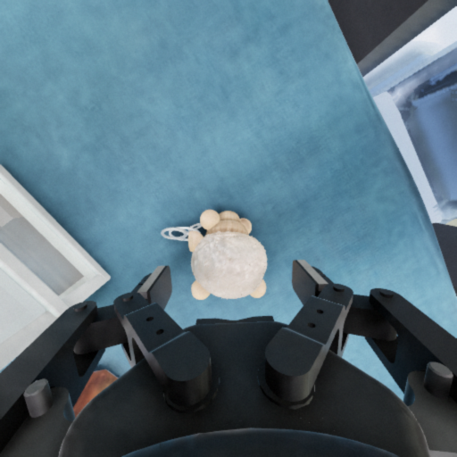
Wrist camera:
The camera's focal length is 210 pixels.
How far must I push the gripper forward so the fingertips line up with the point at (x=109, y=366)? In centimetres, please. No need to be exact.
6

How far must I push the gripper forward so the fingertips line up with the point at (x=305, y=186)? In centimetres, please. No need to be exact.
6

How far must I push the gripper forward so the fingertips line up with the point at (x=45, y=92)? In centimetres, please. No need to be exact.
6

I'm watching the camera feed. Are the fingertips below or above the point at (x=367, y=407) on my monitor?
Above.

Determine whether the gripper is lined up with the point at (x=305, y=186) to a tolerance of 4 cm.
Nope.

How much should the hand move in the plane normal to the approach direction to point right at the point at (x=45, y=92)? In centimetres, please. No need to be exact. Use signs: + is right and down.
-16, -14

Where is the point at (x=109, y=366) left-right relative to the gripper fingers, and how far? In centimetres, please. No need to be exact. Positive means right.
-14

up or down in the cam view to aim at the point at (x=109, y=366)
down

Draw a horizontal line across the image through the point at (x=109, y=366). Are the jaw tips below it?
Nope.

